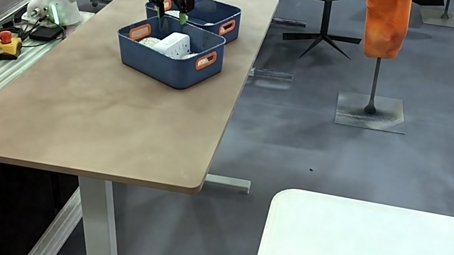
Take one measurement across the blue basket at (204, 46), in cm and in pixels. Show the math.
True span ≈ 32.2 cm
Edge pixels: (117, 31), (220, 71)
Span in pixels = √((220 - 117)² + (71 - 31)²) = 110 px
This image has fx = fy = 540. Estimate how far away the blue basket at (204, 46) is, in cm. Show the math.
Depth = focal length · true span / span in pixels = 540 · 32.2 / 110 = 158.1 cm
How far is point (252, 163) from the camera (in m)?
2.64
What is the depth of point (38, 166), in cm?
115.6
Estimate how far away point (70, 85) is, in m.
1.45
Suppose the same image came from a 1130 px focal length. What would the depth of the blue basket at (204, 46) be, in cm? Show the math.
Depth = focal length · true span / span in pixels = 1130 · 32.2 / 110 = 330.8 cm
